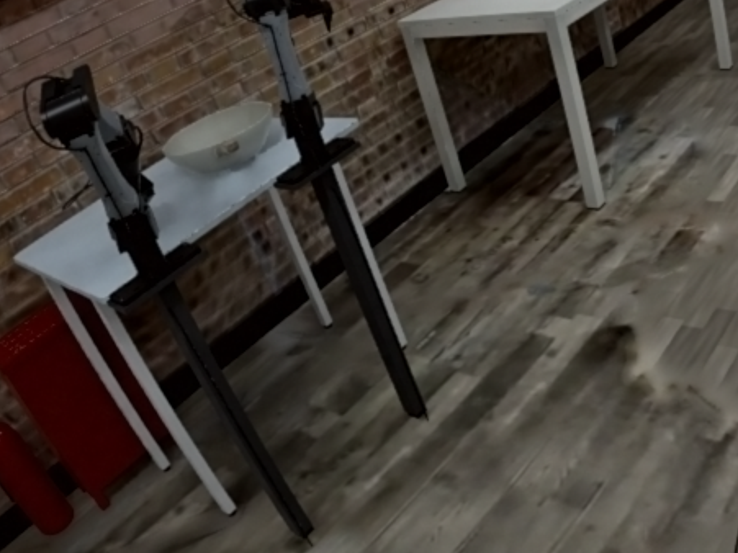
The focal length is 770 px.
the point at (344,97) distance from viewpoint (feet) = 9.1
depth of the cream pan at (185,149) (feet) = 6.7
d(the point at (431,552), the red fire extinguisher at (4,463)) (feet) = 3.9
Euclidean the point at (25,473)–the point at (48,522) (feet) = 0.6
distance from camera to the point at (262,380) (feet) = 8.0
